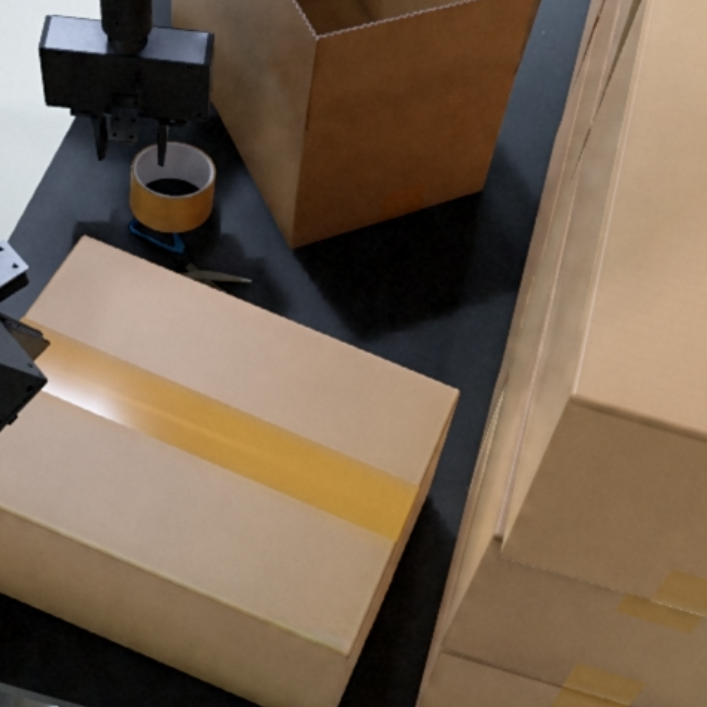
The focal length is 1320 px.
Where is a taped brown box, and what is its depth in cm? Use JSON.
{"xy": [282, 460], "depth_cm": 105.2}
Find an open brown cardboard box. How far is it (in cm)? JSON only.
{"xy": [332, 37], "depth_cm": 118.6}
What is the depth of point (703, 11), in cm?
86.0
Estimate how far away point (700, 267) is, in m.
0.73
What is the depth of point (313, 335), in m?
1.13
